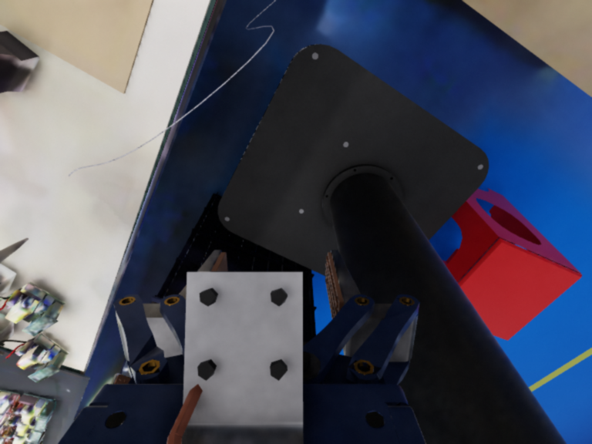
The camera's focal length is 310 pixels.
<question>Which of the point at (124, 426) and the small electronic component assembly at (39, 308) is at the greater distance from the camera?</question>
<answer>small electronic component assembly at (39, 308)</answer>
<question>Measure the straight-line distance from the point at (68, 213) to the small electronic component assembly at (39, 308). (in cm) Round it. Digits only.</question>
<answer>14</answer>
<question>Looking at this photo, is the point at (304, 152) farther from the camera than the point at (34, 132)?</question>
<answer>yes</answer>
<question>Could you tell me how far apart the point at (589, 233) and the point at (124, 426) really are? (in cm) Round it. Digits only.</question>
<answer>170</answer>
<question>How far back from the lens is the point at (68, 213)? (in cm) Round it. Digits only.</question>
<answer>36</answer>
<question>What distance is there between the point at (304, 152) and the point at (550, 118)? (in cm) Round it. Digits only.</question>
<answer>91</answer>
